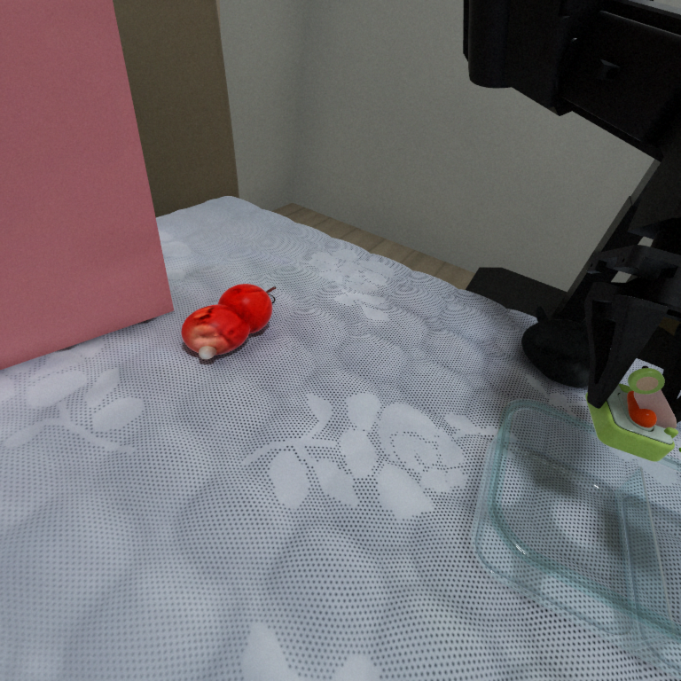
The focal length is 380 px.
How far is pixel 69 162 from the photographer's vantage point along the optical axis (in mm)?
274

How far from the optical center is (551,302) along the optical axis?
1120 millimetres

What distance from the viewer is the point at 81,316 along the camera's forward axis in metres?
0.335

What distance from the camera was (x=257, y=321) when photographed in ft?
1.246

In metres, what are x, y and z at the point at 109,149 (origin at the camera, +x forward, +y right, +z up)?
(0.288, -0.175, 0.145)

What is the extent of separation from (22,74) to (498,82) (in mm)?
440

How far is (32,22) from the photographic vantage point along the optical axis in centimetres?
22.7

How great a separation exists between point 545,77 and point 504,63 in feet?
0.268

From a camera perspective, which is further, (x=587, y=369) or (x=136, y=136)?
(x=587, y=369)

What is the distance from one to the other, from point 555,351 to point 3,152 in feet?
1.610

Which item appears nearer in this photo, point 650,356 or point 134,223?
point 134,223

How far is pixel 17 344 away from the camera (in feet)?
1.016

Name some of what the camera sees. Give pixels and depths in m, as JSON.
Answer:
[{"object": "red keychain", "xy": [200, 332], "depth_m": 0.343}, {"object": "green toy keychain", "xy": [641, 410], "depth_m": 0.240}]

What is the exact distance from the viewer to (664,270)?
0.225m

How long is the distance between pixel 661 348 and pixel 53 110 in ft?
4.326

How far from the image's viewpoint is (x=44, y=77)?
0.243 metres

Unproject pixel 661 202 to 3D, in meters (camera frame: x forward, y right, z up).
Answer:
(0.237, 0.200, 0.086)

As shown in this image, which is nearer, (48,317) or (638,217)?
(638,217)
